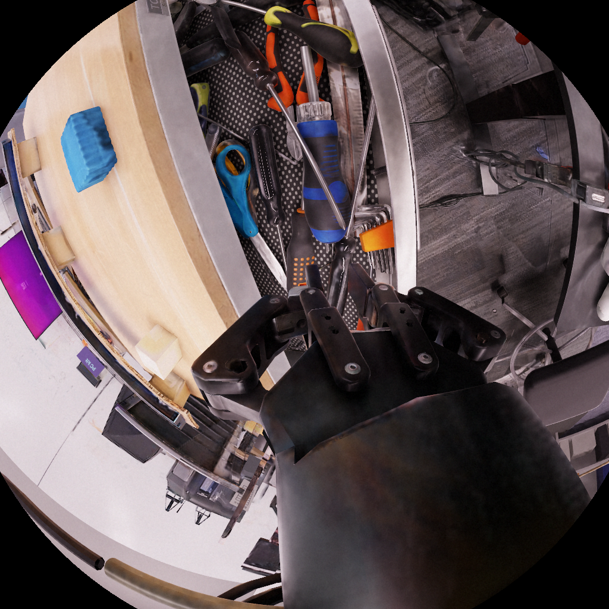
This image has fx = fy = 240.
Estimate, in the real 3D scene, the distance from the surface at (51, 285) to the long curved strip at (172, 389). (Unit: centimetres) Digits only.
30.8

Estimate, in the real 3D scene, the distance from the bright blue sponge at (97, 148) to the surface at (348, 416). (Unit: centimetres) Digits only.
23.4

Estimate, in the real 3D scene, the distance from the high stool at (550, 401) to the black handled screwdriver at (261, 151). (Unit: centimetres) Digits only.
112.8

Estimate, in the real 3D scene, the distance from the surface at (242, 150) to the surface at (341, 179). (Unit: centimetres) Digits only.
10.3

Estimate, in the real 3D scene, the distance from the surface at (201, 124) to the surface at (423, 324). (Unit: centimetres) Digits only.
28.0

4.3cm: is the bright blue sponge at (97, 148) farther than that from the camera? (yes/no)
yes

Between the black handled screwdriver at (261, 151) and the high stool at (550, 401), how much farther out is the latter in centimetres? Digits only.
31.1

